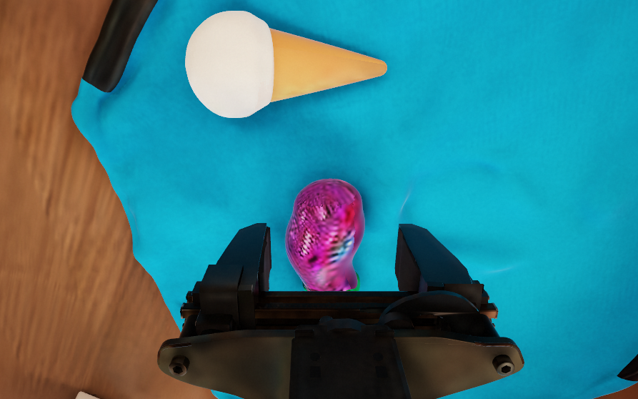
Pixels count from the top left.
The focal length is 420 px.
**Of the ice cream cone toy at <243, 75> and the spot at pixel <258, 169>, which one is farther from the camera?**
Probably the spot at pixel <258, 169>.

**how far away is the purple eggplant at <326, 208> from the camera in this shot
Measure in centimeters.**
Estimated at 16.7 cm.

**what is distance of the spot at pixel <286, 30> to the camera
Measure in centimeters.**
Maybe 16.6 cm.

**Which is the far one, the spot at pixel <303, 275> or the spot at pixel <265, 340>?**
The spot at pixel <303, 275>, it's more distant.

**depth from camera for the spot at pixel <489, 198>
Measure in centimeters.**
Its depth is about 20.2 cm.

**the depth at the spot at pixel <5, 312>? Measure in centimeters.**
Maybe 22.2 cm.

